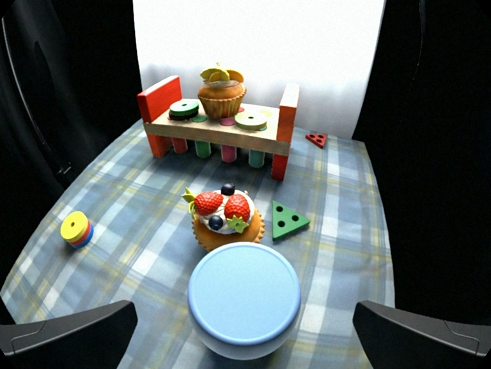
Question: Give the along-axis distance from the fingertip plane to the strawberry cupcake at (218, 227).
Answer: 100 millimetres

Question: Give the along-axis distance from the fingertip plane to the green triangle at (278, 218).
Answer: 167 millimetres

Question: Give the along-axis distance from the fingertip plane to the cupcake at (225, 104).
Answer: 185 millimetres

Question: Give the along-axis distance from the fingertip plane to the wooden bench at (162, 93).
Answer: 211 millimetres

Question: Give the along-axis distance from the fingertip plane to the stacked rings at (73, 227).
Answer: 124 millimetres

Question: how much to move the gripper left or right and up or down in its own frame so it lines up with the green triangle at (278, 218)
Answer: 38 millimetres right / 11 millimetres up

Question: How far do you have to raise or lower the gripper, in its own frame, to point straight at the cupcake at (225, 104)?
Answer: 152 millimetres up

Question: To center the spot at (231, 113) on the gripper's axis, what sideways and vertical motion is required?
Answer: 19 millimetres left / 147 millimetres up

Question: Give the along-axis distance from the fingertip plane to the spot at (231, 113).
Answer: 209 millimetres

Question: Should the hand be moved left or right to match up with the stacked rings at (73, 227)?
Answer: Left

